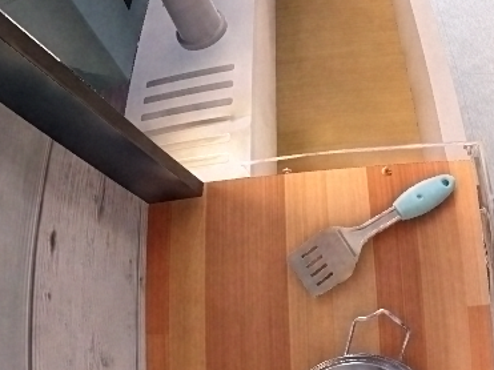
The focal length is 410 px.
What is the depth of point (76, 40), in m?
0.22
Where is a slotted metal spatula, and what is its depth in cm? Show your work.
Pixel: (348, 245)
Edges: (300, 279), (439, 175)
Size in the image = sqrt((439 - 300)^2 + (279 - 175)^2) = 174 px
Real size: about 11.7 cm
Depth = focal length * real size / size in the image = 410 * 11.7 / 174 = 27.6 cm
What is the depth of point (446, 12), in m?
0.91
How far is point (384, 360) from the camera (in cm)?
22.1
